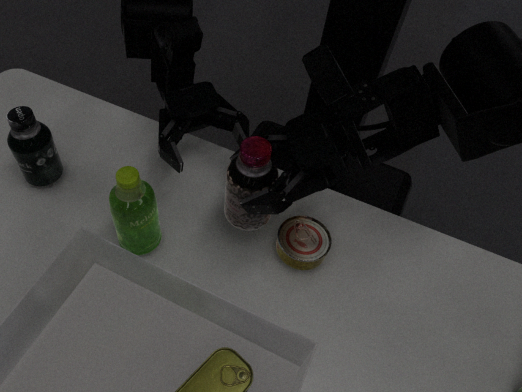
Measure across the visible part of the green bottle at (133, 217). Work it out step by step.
Actual span ≈ 6.2 cm
Edges: (113, 221), (158, 214)
Span in pixels = √((158 − 113)² + (221 − 214)²) = 46 px
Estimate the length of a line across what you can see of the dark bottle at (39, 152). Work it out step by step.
Actual span ≈ 6.4 cm
Edges: (16, 161), (56, 146)
Span in pixels = √((56 − 16)² + (161 − 146)²) = 43 px
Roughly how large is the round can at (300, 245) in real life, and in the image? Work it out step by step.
Actual span ≈ 8.3 cm
Edges: (290, 267), (314, 218)
Span in pixels = √((314 − 290)² + (267 − 218)²) = 55 px
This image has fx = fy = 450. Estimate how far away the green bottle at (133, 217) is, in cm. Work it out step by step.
Depth = focal length × actual span / span in pixels = 450 × 6.2 / 46 = 60.7 cm
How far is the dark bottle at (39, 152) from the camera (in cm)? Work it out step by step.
Depth = focal length × actual span / span in pixels = 450 × 6.4 / 43 = 67.0 cm
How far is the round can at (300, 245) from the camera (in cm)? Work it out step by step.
Depth = focal length × actual span / span in pixels = 450 × 8.3 / 55 = 67.9 cm
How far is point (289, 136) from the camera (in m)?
0.546
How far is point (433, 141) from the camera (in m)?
1.923
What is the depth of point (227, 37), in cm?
237.0
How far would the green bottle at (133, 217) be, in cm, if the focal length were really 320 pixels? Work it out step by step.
Depth = focal length × actual span / span in pixels = 320 × 6.2 / 46 = 43.1 cm
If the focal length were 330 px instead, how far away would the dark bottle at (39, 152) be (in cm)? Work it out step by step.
Depth = focal length × actual span / span in pixels = 330 × 6.4 / 43 = 49.1 cm
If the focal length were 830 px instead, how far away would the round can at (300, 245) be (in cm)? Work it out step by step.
Depth = focal length × actual span / span in pixels = 830 × 8.3 / 55 = 125.3 cm
